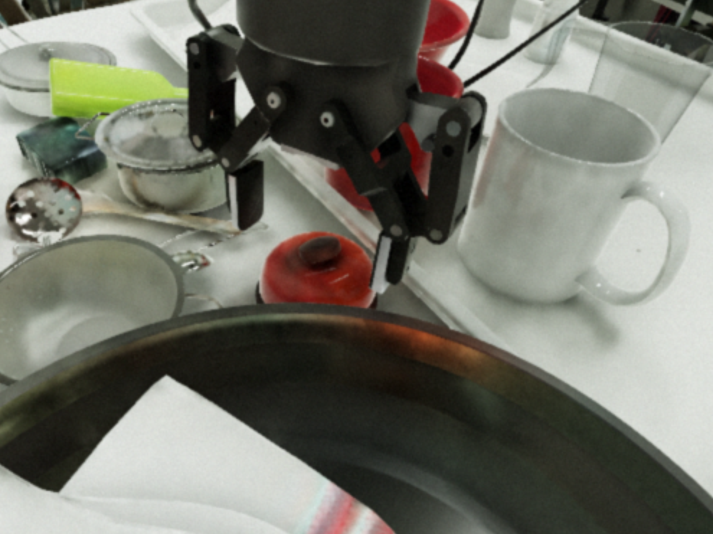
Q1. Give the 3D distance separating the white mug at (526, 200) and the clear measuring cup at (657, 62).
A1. 191 millimeters

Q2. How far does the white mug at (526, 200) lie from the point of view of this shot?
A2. 284 millimeters

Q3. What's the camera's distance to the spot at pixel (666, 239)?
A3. 384 millimeters

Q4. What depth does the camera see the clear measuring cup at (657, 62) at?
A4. 388 millimeters

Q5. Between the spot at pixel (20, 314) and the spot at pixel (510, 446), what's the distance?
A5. 244 millimeters

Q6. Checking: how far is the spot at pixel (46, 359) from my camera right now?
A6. 258 millimeters

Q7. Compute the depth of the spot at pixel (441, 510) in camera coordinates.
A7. 233 millimeters

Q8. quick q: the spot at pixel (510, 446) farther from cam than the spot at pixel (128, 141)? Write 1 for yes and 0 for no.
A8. 0

